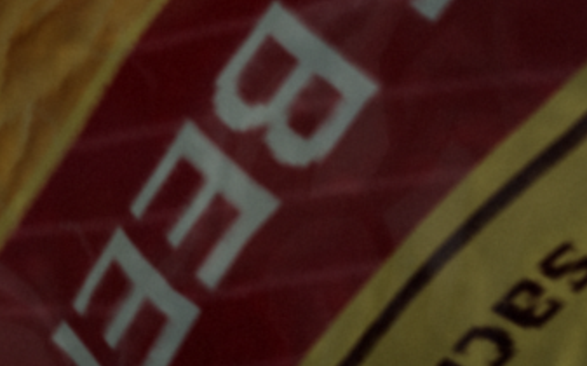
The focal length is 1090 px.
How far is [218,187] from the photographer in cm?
6.2

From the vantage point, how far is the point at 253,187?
6.1cm

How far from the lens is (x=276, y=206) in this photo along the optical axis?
6.1cm

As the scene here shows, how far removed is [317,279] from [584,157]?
1.6 centimetres

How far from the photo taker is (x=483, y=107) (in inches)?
2.16

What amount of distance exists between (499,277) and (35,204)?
0.103ft

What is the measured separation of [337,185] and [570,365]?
0.016 meters

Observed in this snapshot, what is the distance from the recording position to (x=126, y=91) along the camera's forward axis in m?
0.066

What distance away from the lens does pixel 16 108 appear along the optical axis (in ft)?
0.240

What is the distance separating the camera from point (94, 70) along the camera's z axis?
0.068 metres

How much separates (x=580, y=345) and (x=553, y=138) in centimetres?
1.1

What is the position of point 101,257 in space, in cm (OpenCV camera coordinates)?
(-1.2, 0.4, 6.7)

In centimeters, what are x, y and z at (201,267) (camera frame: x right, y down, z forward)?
(-0.5, 0.5, 6.3)

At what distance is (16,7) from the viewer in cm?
7.3

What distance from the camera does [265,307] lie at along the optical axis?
6.2 centimetres

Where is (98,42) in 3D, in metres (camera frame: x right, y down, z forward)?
(-0.012, -0.009, 0.068)
